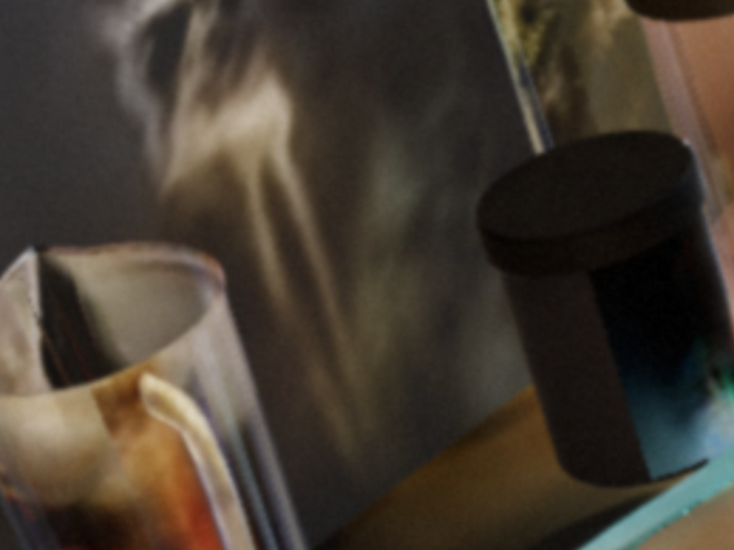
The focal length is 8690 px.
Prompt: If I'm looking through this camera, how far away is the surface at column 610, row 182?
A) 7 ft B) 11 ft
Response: B)

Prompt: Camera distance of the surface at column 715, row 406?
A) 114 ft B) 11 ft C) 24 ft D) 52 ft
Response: B)

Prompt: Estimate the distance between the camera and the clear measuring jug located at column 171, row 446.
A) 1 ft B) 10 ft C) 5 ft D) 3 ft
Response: B)

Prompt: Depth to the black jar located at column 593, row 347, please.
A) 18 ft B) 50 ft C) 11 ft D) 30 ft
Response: C)

